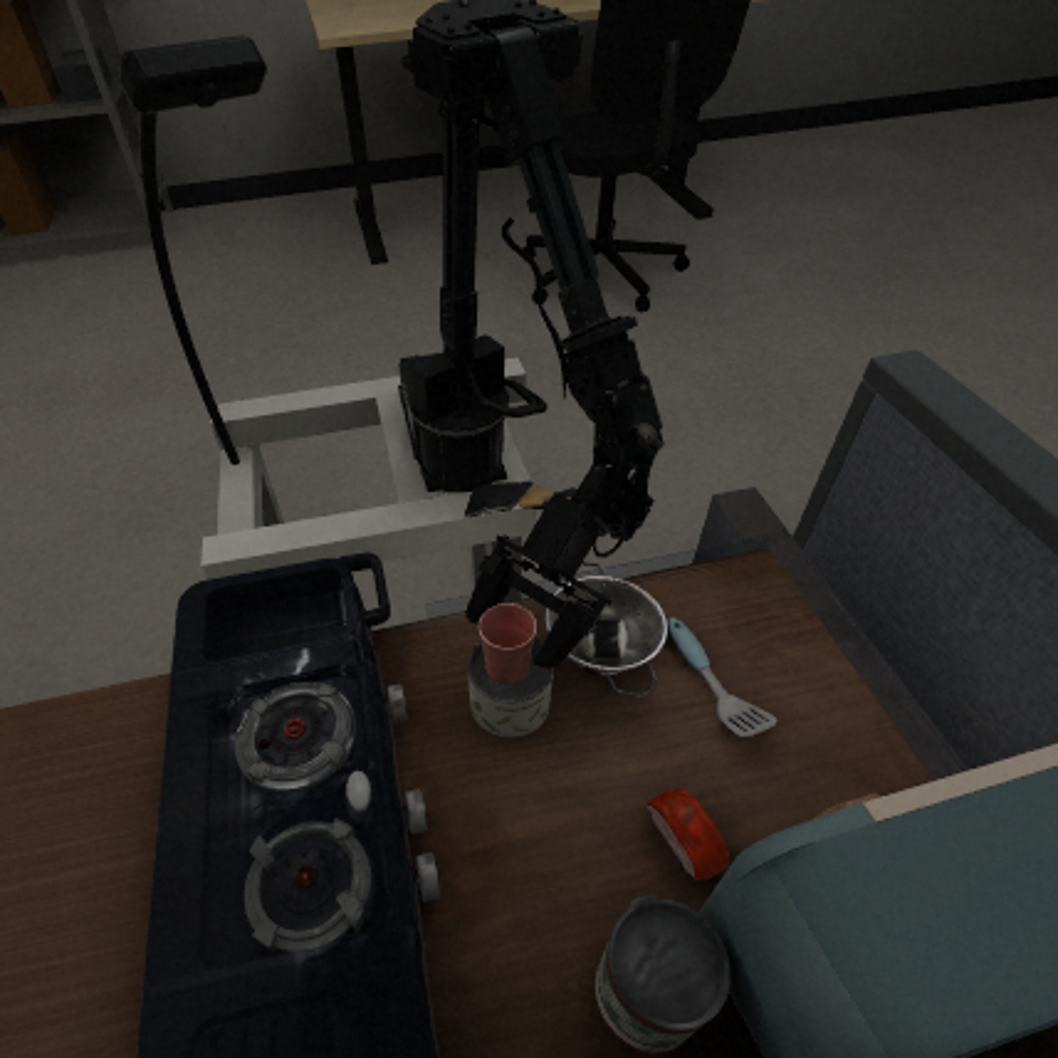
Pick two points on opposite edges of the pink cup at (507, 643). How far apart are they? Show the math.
Actual size ≈ 6.0 cm
Endpoints: (507, 603), (507, 684)
Apparent size = 684 - 603 = 81 px
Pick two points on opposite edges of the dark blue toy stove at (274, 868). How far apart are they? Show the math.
Actual size ≈ 17.8 cm
Endpoints: (153, 868), (435, 868)
Apparent size = 435 - 153 = 282 px
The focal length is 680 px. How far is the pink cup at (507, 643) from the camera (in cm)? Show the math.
Depth = focal length * actual size / apparent size = 680 * 6.0 / 81 = 50.4 cm
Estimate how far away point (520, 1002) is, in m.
0.416
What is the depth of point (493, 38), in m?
0.405
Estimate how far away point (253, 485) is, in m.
0.800
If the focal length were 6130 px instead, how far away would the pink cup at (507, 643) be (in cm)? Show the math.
Depth = focal length * actual size / apparent size = 6130 * 6.0 / 81 = 454.1 cm
